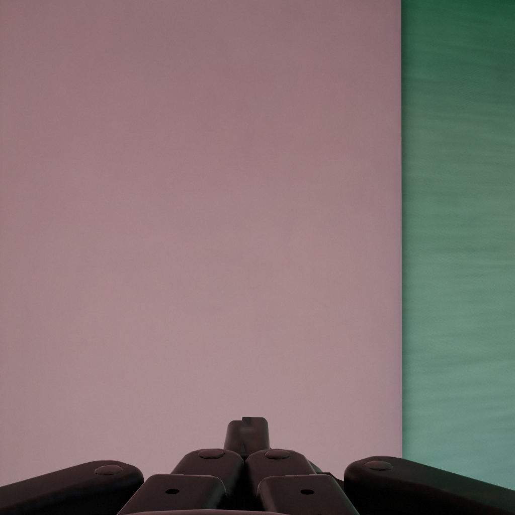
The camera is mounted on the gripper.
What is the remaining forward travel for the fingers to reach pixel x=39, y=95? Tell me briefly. 22.3 centimeters forward.
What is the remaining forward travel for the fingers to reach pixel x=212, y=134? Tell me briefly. 26.1 centimeters forward.
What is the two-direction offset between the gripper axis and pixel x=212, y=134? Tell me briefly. Shift 2.9 centimeters to the left and 14.6 centimeters up.
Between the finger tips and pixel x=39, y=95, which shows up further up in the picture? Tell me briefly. Pixel x=39, y=95 is further up in the picture.
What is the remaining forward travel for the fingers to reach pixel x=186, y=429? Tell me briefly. 25.3 centimeters forward.
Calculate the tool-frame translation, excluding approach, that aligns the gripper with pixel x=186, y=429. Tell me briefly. Move 4.6 centimeters to the left and 5.9 centimeters down.
